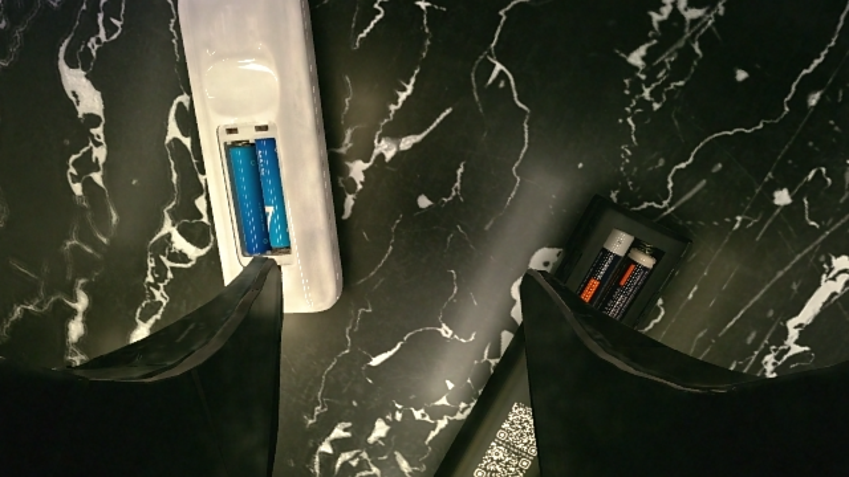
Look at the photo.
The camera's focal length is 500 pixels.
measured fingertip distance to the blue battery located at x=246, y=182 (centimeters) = 8.7
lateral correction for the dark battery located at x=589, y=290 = right
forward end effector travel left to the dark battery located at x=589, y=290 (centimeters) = 1.9
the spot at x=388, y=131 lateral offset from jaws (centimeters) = left by 1.0
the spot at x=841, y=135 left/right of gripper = right
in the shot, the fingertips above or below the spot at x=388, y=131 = below
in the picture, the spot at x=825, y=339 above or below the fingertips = below
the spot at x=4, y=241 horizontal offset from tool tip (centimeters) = left by 19.8
